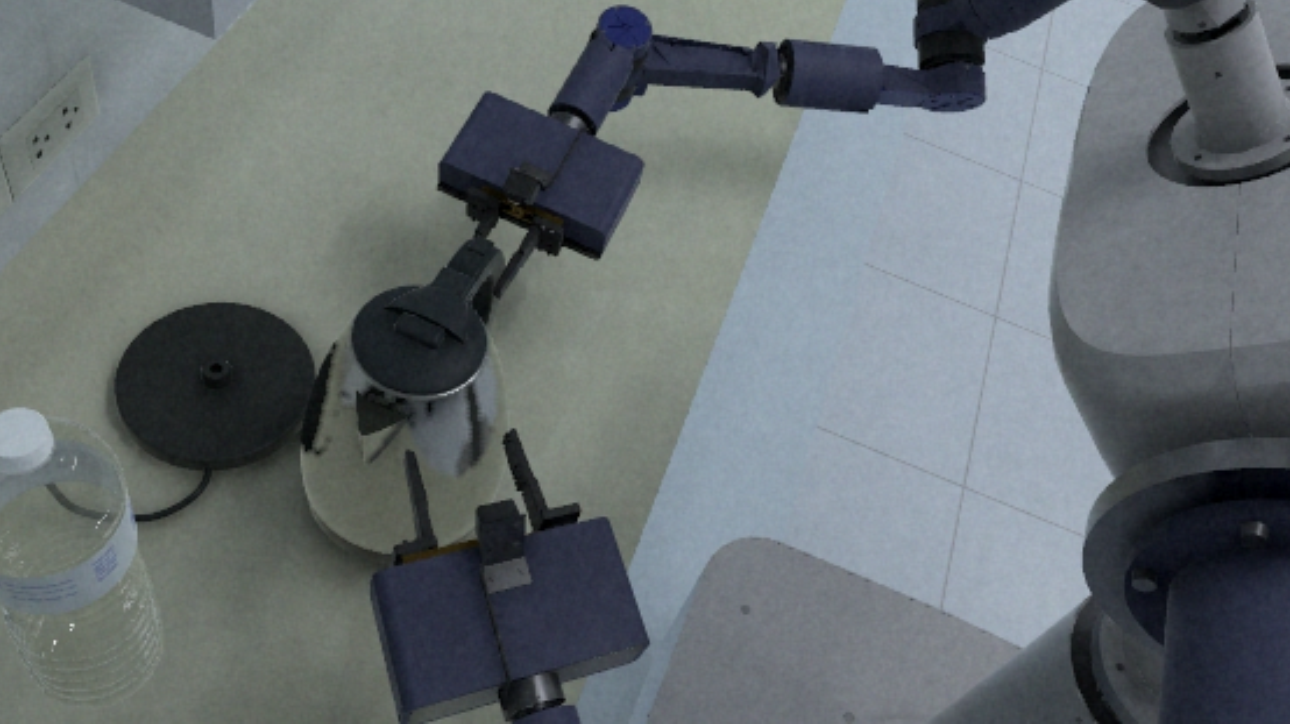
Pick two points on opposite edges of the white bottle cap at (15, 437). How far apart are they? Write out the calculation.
Actual size ≈ 3.3 cm
Edges: (3, 412), (31, 467)
Size in the image = √((31 - 3)² + (467 - 412)²) = 62 px
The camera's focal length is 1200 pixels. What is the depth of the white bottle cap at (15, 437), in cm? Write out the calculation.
Depth = focal length × actual size / size in the image = 1200 × 3.3 / 62 = 63.9 cm
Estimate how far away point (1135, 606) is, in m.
0.54
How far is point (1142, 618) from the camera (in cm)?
54.1
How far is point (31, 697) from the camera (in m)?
0.84
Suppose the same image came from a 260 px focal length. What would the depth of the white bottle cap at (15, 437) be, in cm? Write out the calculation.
Depth = focal length × actual size / size in the image = 260 × 3.3 / 62 = 13.8 cm
